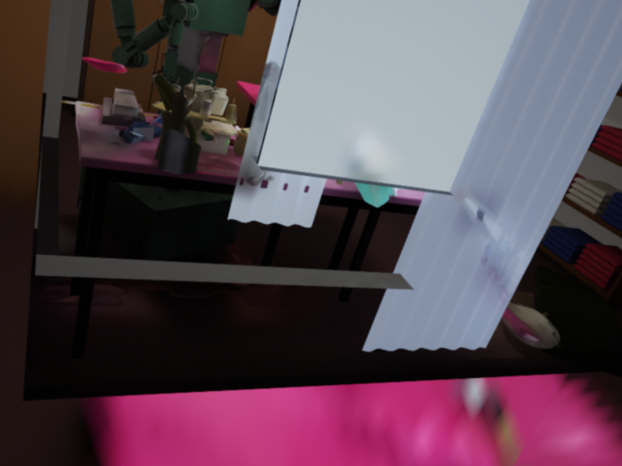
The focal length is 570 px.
### What depth does the camera see the beige-grey box located at (x=125, y=107) at, in meters? Tell me briefly.
The beige-grey box located at (x=125, y=107) appears at a camera distance of 1.89 m.

### What depth does the camera see the spot at pixel (x=92, y=243) at, in meters? Tell me briefly.
The spot at pixel (x=92, y=243) appears at a camera distance of 1.76 m.

### What depth does the camera see the spot at pixel (x=191, y=6) at, in meters? Tell me briefly.
The spot at pixel (x=191, y=6) appears at a camera distance of 1.94 m.

### What depth does the camera see the spot at pixel (x=152, y=179) at, in meters? Tell me briefly.
The spot at pixel (x=152, y=179) appears at a camera distance of 1.73 m.

### What depth does the camera see the spot at pixel (x=207, y=90) at, in meters? Tell me briefly.
The spot at pixel (x=207, y=90) appears at a camera distance of 1.83 m.

### What depth does the camera see the spot at pixel (x=130, y=233) at, in meters? Tell me briefly.
The spot at pixel (x=130, y=233) appears at a camera distance of 2.50 m.

